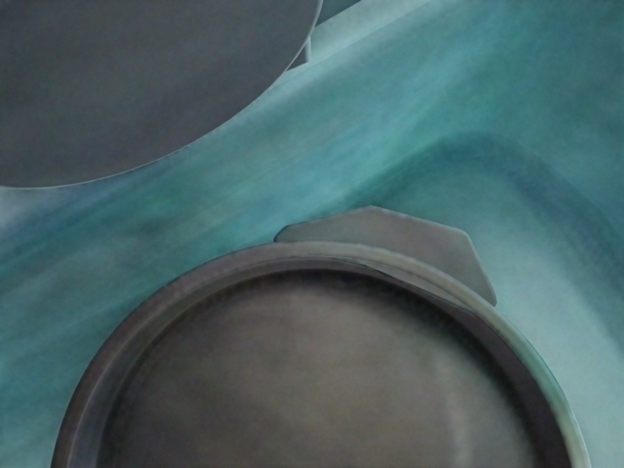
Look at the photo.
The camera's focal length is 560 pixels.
Which sits in front relative to the camera, pixel 438,283 or pixel 302,185? Answer: pixel 438,283
what depth is pixel 368,287 at
(Unit: cm) Number only. Answer: 7.7
How far off is pixel 457,262 from whoever took this picture, in cm? Number only. Answer: 6.9
I'm trying to figure out if pixel 0,81 or pixel 98,391 is closer to the camera. Which? Answer: pixel 0,81
I'm wondering how far pixel 0,81 is from pixel 457,262. (Unit: cm) Number only. Answer: 5.5
Along the viewing direction, how far away is pixel 159,258, in cm? Number only. Answer: 10.2
How far apart are pixel 98,391 and pixel 368,287 in real space, point to point, in cm? Number only. Answer: 3.7
